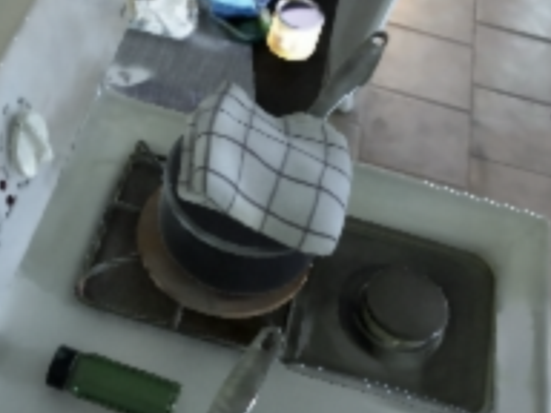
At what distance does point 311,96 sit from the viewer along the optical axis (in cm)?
134.4

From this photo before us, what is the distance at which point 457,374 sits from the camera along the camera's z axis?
900 millimetres

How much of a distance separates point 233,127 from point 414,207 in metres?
0.338

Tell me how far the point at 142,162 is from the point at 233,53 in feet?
1.466

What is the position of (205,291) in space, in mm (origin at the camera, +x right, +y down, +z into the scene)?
(-69, 83, 812)

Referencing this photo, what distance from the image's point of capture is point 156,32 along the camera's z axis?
1336 millimetres

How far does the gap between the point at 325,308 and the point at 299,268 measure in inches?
4.80

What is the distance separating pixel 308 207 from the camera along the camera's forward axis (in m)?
0.734

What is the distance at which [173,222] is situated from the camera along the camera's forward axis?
2.545 ft

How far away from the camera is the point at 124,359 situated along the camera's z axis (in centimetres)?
79.9

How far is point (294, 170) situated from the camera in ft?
2.463

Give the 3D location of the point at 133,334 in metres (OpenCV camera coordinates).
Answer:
(-0.142, 0.127, 0.819)

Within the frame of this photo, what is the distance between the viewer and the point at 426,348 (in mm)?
909
